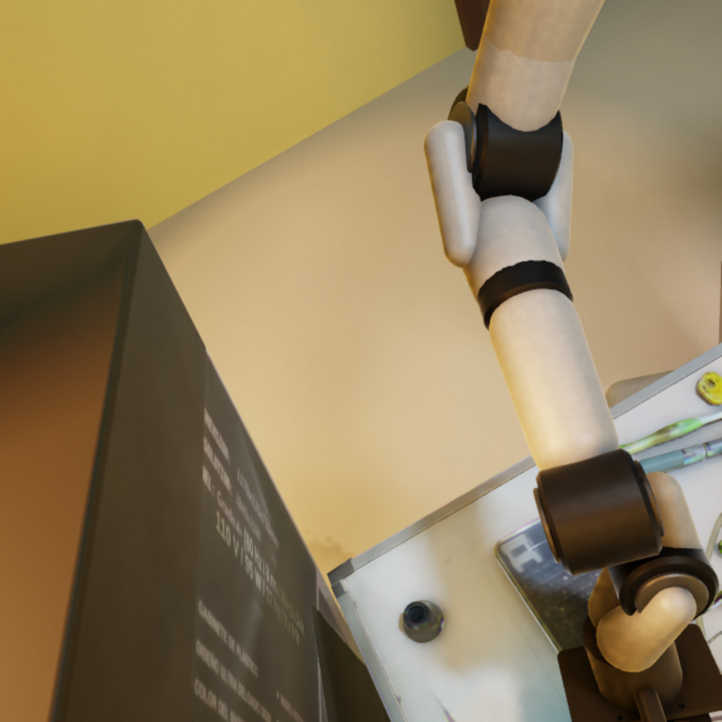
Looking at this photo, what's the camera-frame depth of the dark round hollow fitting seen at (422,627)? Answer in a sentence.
Measured from the camera, the dark round hollow fitting seen at (422,627) is 26.8 inches away.
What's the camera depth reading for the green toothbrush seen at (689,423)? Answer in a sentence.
The estimated depth of the green toothbrush seen at (689,423) from the camera is 28.3 inches.
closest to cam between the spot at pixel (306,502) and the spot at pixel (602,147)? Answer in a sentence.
Of the spot at pixel (602,147) and the spot at pixel (306,502), the one nearer the lens is the spot at pixel (306,502).
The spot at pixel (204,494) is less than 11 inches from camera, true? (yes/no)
No.
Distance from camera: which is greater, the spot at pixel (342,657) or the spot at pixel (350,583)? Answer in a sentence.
Of the spot at pixel (342,657) and the spot at pixel (350,583), the more remote from the camera is the spot at pixel (342,657).
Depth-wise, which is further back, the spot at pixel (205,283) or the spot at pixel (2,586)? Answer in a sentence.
Comparing the spot at pixel (205,283) with the spot at pixel (2,586), the object at greater depth is the spot at pixel (205,283).
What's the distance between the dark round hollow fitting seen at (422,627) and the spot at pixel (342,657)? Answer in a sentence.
Between the dark round hollow fitting seen at (422,627) and the spot at pixel (342,657), the distance is 12.6 inches.
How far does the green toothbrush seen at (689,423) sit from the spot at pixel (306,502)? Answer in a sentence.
The green toothbrush seen at (689,423) lies at a distance from the spot at pixel (306,502) of about 44.6 inches.
